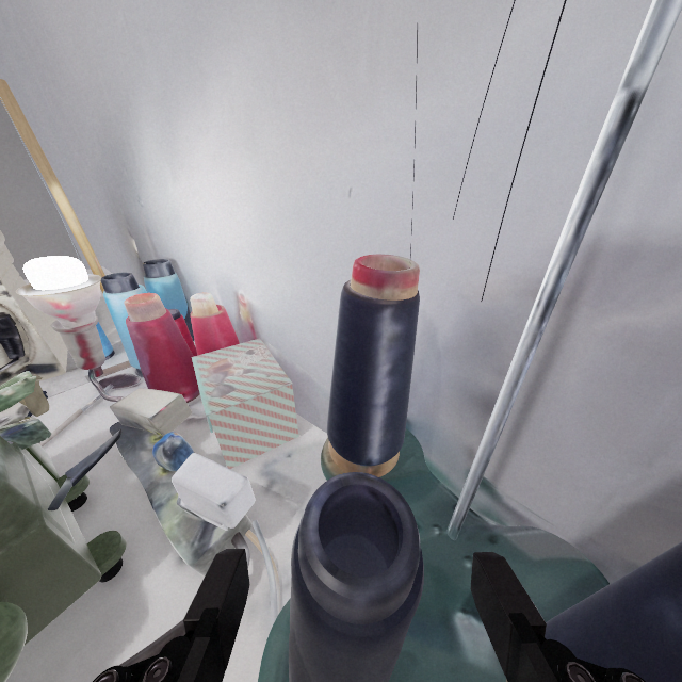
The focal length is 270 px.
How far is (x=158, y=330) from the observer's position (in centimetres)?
38.0

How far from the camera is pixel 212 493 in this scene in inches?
8.67

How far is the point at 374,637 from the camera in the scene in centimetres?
6.4

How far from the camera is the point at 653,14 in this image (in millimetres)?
64

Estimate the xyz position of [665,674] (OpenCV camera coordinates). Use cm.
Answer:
(8.8, 9.0, 7.3)

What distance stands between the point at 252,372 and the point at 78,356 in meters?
0.209

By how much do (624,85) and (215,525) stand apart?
0.358m

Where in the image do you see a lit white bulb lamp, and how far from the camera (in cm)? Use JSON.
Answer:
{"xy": [72, 311], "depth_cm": 30.2}

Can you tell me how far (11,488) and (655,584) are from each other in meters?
0.324

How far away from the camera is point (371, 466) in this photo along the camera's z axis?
0.715 feet

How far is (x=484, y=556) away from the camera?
8.2 centimetres

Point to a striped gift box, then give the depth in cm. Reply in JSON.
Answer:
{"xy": [257, 403], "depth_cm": 32.3}

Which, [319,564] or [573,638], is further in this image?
[573,638]

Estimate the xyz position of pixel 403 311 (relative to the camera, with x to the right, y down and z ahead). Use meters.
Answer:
(0.036, -0.017, 0.154)

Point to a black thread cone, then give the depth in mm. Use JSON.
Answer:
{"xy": [356, 614], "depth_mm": 62}

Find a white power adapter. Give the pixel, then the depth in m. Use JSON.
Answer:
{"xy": [206, 476], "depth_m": 0.232}

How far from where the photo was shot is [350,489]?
8.5 centimetres

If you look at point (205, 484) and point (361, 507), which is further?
point (205, 484)

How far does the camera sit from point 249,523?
0.281 metres

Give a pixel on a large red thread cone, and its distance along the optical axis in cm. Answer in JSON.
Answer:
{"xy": [209, 333], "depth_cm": 39.1}

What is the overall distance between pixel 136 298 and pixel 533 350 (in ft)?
1.524
